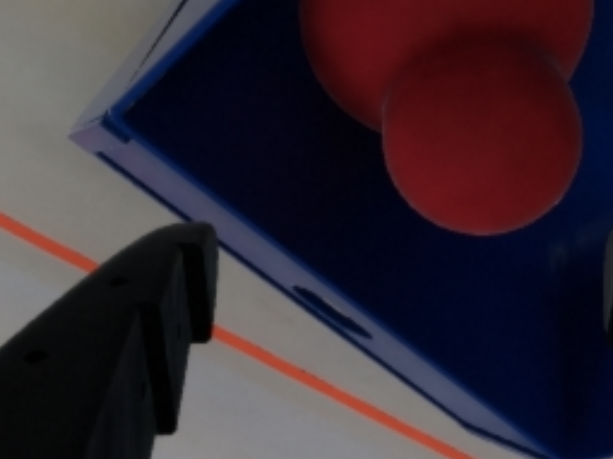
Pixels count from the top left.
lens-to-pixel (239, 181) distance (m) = 0.098
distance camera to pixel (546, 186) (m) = 0.089
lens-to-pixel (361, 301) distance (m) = 0.106
